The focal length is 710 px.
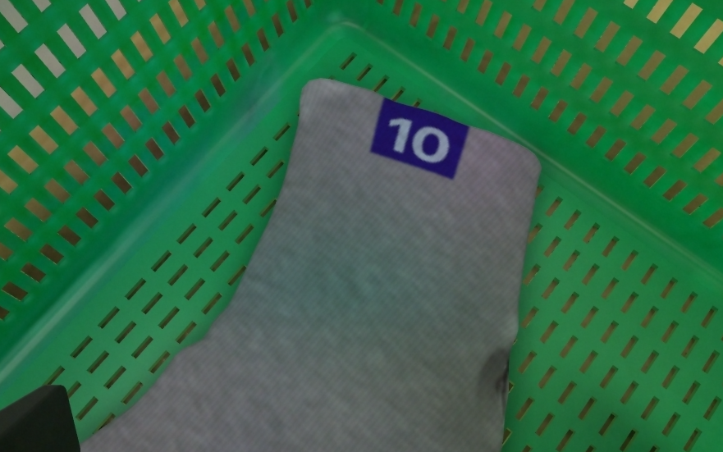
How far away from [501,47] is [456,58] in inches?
0.80

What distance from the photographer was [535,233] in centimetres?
24.7

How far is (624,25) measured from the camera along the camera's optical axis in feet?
0.655

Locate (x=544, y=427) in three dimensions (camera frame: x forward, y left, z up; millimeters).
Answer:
(226, -58, -64)

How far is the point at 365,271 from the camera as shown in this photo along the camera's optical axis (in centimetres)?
22.1

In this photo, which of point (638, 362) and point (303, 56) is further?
point (303, 56)

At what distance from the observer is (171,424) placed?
20.8 centimetres

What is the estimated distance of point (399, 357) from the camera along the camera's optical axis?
8.46 inches

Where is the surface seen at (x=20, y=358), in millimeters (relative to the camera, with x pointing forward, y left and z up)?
(224, 109, -42)

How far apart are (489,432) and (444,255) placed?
0.180ft

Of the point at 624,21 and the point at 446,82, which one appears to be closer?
the point at 624,21

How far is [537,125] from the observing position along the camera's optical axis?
0.247m

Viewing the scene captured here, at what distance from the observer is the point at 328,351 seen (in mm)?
215

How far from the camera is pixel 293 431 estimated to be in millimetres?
209

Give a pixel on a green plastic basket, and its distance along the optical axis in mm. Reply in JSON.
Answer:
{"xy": [473, 94], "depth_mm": 255}

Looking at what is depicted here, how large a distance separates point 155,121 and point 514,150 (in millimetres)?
116

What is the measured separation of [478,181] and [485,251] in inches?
0.89

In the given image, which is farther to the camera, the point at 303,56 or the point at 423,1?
the point at 303,56
